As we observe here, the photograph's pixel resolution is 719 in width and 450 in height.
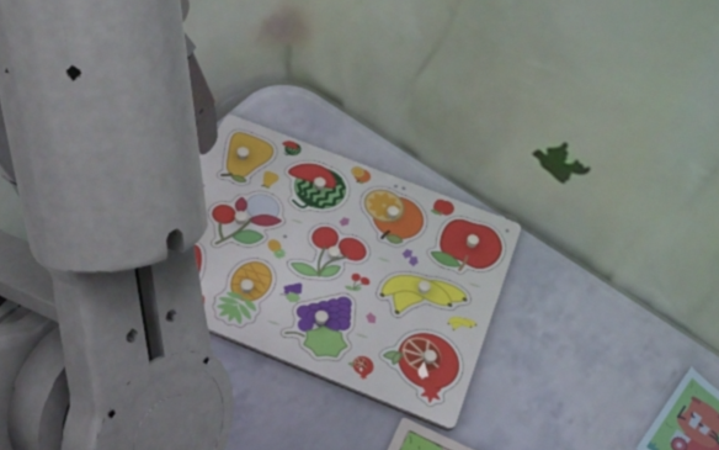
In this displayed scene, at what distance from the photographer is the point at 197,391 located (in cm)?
44.9

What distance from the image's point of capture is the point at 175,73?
37.0cm

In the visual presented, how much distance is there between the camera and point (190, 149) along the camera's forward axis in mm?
386

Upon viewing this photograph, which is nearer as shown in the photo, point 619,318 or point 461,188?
point 619,318

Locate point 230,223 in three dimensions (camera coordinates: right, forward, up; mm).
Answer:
(-113, 845, 1)

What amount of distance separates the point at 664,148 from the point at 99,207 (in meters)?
0.540

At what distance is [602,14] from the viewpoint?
0.723 metres

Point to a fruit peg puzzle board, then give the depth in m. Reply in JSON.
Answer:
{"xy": [361, 284], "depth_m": 0.829}

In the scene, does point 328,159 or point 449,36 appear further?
point 328,159

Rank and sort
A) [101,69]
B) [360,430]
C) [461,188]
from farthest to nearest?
[461,188], [360,430], [101,69]

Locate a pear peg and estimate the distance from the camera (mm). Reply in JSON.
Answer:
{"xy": [238, 149], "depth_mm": 884}

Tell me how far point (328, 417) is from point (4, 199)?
0.305 m

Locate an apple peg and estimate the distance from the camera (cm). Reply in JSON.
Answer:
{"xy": [465, 250], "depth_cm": 86.5}

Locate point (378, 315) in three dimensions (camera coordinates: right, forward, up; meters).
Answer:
(0.016, 0.814, -0.077)

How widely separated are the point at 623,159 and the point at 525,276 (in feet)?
0.461

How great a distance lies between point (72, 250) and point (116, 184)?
0.110 ft

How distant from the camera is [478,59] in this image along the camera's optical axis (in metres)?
0.819

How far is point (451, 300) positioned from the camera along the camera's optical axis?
833 millimetres

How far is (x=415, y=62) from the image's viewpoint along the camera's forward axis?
87.8cm

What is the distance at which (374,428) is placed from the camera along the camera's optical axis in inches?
30.03
